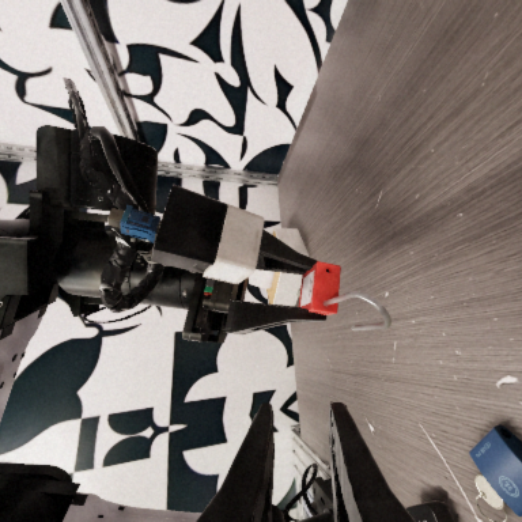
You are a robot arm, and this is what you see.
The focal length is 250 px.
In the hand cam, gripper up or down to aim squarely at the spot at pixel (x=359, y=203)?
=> up
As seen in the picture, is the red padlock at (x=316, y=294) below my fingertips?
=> Nope
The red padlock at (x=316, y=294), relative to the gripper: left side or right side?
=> right
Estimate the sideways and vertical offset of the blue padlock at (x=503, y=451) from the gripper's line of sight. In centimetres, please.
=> right 13.3, down 9.3
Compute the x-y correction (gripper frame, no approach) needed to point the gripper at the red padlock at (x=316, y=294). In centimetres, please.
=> right 1.2, down 1.1
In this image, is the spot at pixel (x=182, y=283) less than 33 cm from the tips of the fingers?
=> Yep
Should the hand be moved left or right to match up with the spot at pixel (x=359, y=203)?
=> right
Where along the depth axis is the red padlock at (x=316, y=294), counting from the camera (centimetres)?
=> 19.1
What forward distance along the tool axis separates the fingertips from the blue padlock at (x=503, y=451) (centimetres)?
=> 4.5
